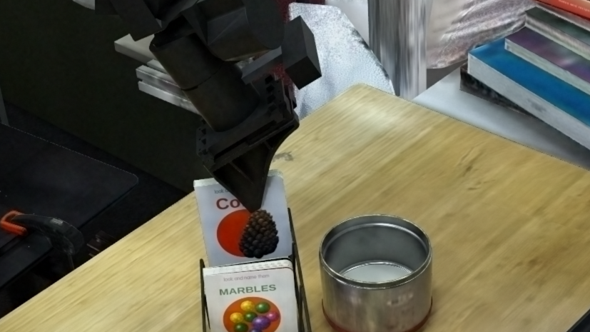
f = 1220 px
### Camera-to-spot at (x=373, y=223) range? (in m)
About 1.30 metres.

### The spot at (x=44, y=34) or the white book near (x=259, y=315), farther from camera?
The spot at (x=44, y=34).

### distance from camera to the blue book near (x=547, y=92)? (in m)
About 1.59 metres.

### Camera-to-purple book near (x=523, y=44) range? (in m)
About 1.66 metres.

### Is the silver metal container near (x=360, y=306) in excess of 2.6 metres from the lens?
Nope.

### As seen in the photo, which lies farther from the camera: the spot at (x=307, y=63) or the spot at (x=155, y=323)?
The spot at (x=155, y=323).

